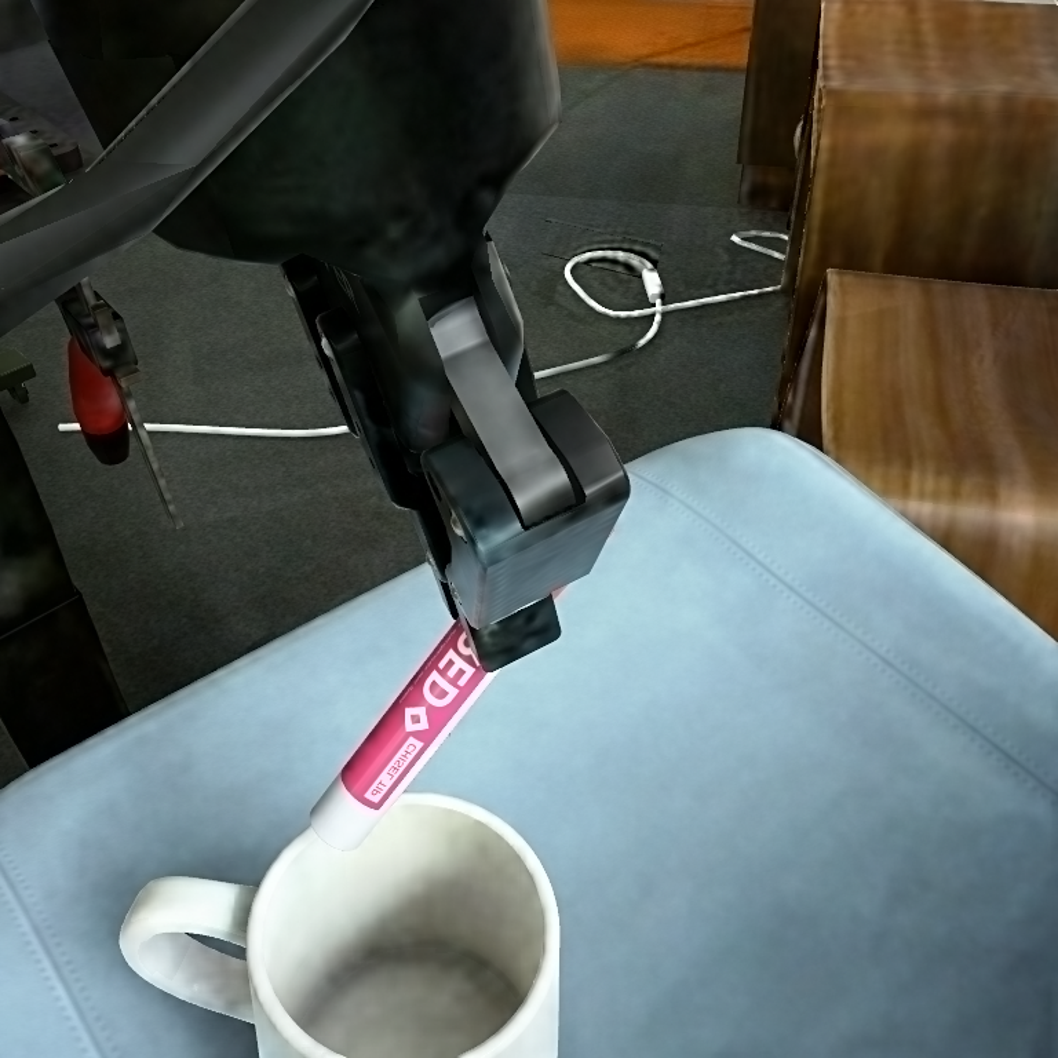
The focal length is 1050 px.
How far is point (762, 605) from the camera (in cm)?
50.4
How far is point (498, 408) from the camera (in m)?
0.165
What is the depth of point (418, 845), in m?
0.343
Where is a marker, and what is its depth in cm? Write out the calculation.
Location: (434, 688)
Edges: (380, 720), (429, 758)
Apparent size = sqrt((429 - 380)**2 + (758 - 720)**2) = 62 px
Real size ~ 1.6 cm
Distance = focal length * real size / apparent size = 1050 * 1.6 / 62 = 27.1 cm
